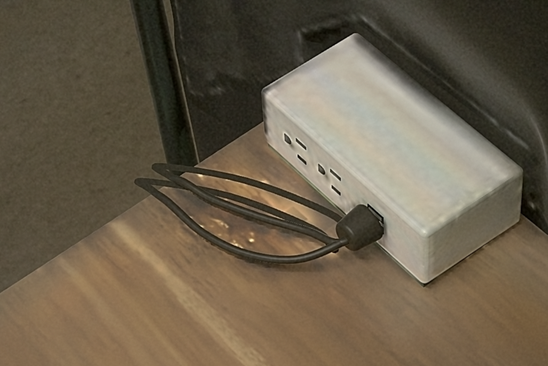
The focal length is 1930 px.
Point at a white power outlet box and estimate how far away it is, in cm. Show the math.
Pixel: (377, 113)
Edge pixels: (274, 263), (421, 85)
Size in pixels = √((421 − 274)² + (263 − 85)²) = 231 px
Actual size ≈ 12.9 cm
Distance from the camera = focal length × actual size / size in pixels = 1930 × 12.9 / 231 = 107.8 cm
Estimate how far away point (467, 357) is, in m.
1.008
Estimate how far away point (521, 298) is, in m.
1.027
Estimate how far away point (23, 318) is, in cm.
105.3
